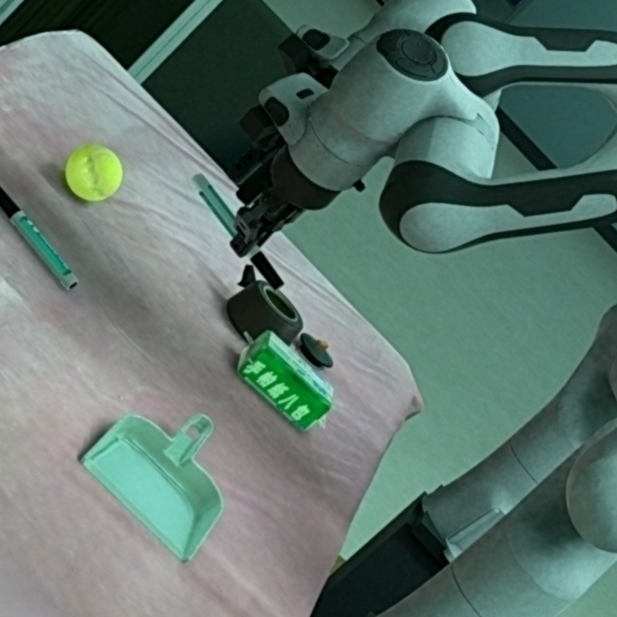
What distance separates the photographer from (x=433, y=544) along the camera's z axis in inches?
93.11

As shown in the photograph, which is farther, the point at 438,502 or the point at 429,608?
the point at 438,502

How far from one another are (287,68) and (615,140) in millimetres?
555

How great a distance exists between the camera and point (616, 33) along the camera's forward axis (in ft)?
6.944

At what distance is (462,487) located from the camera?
94.52 inches

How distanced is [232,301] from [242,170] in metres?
0.312

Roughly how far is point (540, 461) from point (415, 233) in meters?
0.626

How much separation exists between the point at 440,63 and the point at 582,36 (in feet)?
1.129

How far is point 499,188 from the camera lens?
1.785 metres

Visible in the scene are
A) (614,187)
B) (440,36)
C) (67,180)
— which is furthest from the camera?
(67,180)

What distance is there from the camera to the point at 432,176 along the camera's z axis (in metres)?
1.789

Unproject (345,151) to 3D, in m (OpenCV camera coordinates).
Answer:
(0.036, -0.154, 1.873)

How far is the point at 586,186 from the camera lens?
177.0 cm

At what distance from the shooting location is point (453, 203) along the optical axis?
1789mm

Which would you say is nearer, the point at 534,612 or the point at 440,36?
the point at 534,612

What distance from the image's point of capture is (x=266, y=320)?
2389 mm

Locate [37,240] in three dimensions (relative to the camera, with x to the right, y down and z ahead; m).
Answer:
(-0.296, -0.075, 2.100)
